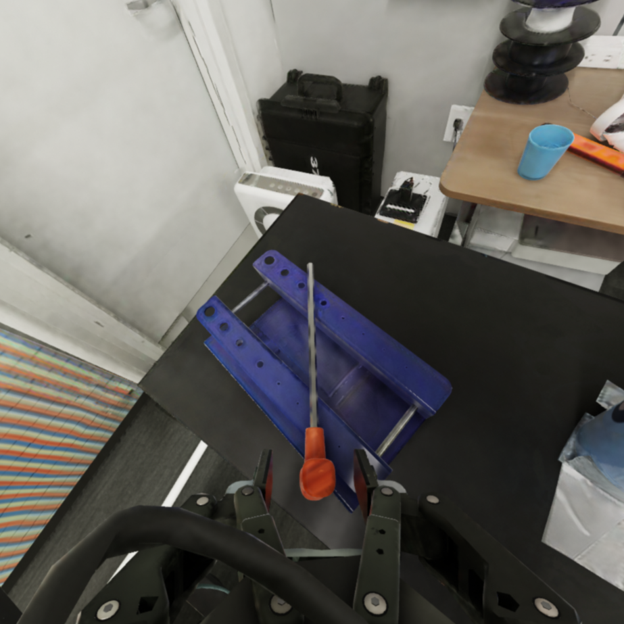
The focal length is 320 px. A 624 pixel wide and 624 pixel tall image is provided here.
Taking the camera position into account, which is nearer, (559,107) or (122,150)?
(559,107)

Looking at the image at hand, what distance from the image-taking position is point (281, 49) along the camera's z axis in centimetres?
127.1

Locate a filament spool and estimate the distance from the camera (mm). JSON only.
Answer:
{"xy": [561, 28], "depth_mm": 713}

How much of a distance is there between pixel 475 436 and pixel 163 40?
1361 mm

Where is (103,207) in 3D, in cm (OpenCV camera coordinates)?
(-69.6, -34.8, 101.1)

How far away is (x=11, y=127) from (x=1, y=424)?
77.2 cm

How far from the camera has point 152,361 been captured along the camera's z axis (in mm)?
1306

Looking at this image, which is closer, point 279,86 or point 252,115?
point 252,115

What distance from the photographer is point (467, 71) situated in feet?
3.465

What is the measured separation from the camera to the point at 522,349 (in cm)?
30.0

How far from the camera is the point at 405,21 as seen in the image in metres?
1.013

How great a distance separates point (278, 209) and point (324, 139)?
33.0cm

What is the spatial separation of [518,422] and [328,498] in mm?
170

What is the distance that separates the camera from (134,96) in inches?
37.83

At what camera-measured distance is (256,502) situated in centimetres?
13.5

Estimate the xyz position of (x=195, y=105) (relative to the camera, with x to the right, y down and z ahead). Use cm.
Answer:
(-45.3, -79.5, 116.6)

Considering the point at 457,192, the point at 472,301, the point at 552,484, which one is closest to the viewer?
the point at 552,484

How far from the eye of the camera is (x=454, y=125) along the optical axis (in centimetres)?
119.0
